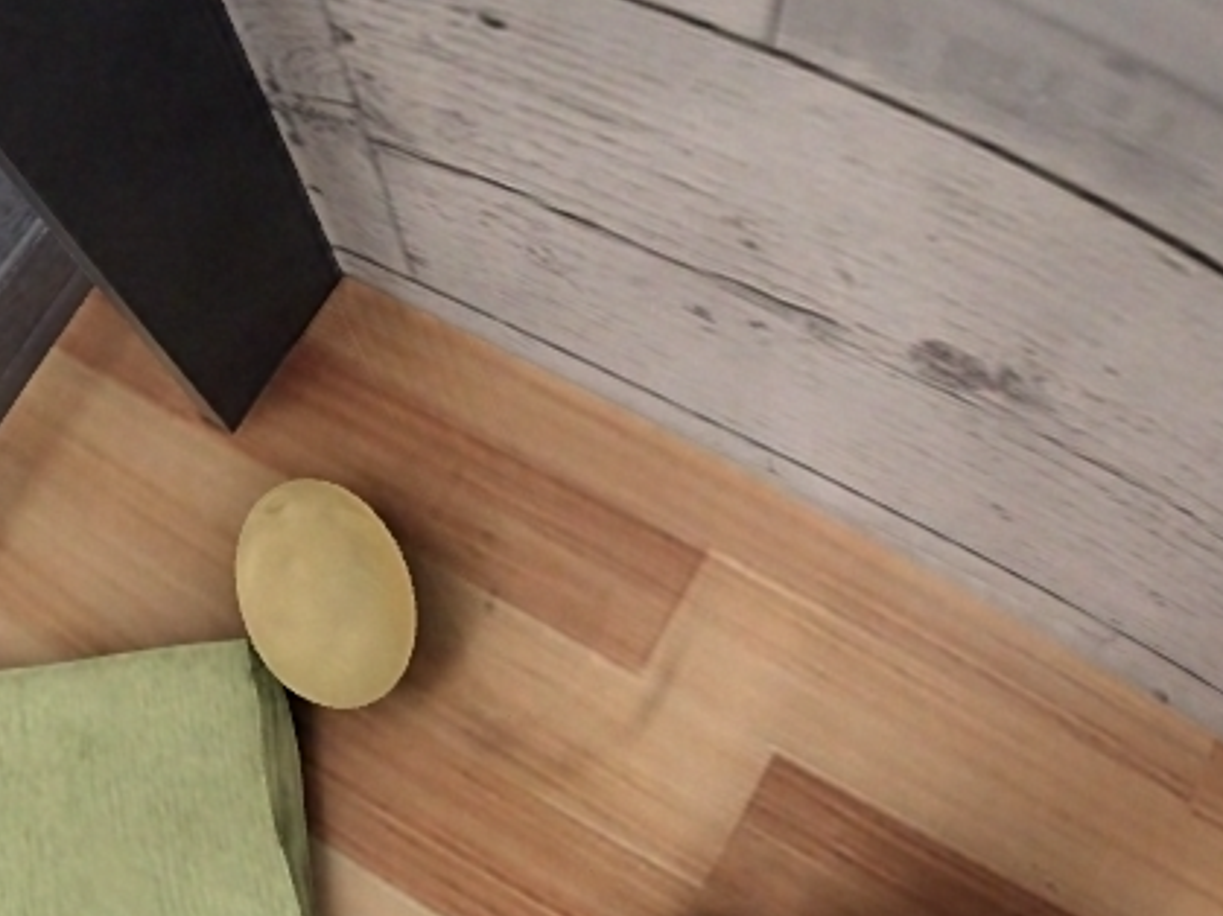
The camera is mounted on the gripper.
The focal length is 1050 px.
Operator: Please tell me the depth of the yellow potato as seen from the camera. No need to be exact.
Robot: 18 cm
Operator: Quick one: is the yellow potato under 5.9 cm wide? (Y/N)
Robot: Y
